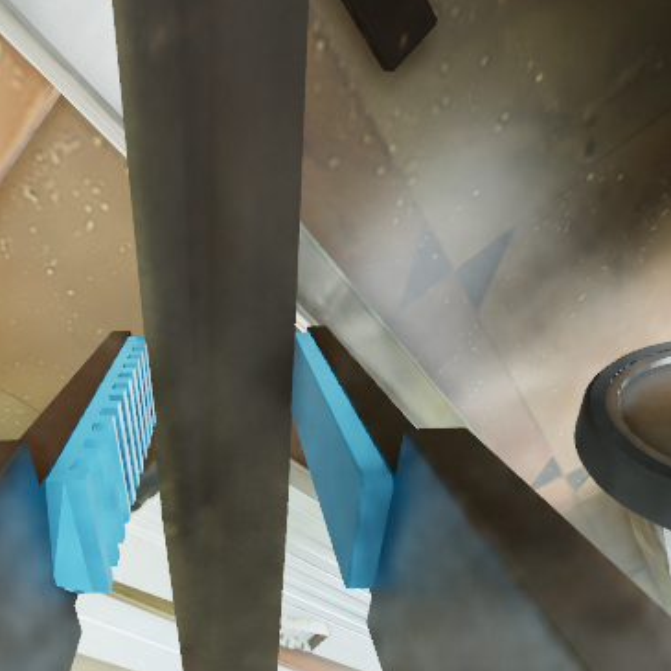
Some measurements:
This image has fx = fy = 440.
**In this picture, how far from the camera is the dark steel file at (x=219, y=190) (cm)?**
It's roughly 7 cm from the lens.

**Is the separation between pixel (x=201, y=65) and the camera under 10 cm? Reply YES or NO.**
YES

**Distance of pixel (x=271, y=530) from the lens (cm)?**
Looks like 10 cm.

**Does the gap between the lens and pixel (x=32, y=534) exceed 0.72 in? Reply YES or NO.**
YES

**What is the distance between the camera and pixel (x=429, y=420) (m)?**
About 0.37 m.

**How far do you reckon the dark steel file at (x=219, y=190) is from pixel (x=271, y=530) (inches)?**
About 3 in.

